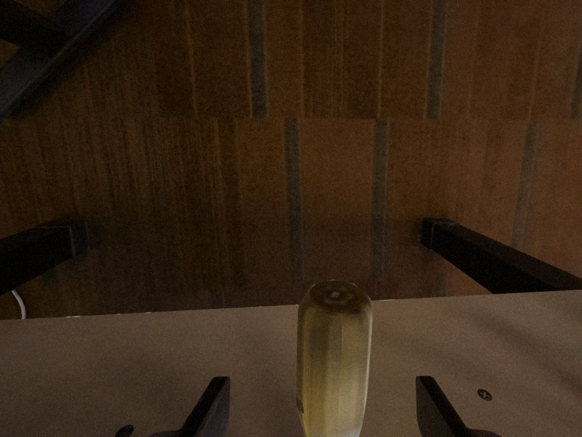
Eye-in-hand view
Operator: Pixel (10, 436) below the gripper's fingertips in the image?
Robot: yes
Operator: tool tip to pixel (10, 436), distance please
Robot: 297 millimeters
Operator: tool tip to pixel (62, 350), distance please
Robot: 367 millimeters
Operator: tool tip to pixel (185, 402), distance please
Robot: 212 millimeters
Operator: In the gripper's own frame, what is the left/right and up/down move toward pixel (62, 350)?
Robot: left 303 millimeters / down 80 millimeters
